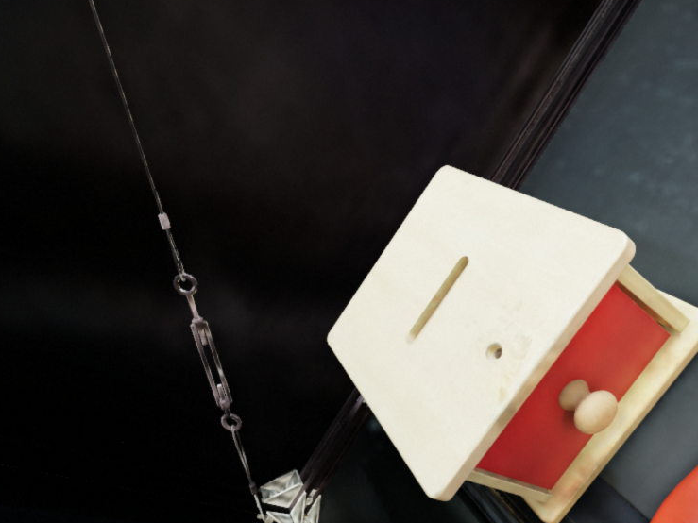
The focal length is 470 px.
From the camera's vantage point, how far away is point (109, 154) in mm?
297

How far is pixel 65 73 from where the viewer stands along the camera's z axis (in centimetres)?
27.4

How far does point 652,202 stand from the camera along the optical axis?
31.5cm

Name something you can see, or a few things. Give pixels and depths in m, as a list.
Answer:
- wooden drawer box (486, 299): 0.244 m

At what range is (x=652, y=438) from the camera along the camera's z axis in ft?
0.84

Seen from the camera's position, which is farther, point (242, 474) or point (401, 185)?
point (242, 474)

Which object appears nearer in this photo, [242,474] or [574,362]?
[574,362]

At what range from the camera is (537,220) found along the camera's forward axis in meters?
0.24

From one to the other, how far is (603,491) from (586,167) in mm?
231

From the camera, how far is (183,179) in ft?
1.05

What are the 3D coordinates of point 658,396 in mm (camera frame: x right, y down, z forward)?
(171, 75, 260)

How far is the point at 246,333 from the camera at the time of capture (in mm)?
378

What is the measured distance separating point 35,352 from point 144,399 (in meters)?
0.08

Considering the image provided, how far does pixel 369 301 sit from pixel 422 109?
0.16 meters

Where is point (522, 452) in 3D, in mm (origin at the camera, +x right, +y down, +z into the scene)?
(92, 101, 249)

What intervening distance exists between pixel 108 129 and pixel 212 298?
0.441 feet

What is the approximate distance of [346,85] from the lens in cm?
34.4

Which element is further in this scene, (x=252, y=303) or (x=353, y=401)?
(x=353, y=401)
